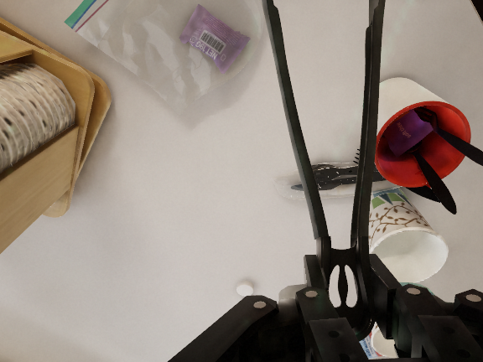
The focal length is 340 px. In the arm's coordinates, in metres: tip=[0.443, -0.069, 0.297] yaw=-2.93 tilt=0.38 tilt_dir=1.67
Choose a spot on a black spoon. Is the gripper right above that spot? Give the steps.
Black spoon: at (433, 179)
Where the gripper would land: (309, 99)
Offset right in the image ≈ 0.117 m
Offset up in the image ≈ -0.046 m
Image right, in the arm's axes = (cos(yaw), sin(yaw)) = (cos(-2.93), sin(-2.93)) = (-0.978, -0.210)
Image up, in the arm's axes = (-sin(yaw), cos(yaw)) = (0.210, -0.978)
Move = offset right × image right + offset up × image up = 0.117 × (-0.978, -0.210) + (-0.046) × (0.210, -0.978) = (-0.124, 0.020) m
New position = tip + move = (0.443, -0.069) + (-0.124, 0.020) = (0.319, -0.049) m
Distance to move = √((-0.124)² + 0.020²) = 0.126 m
Lined up (within 0.02 m)? 0.126 ≥ 0.02, so no
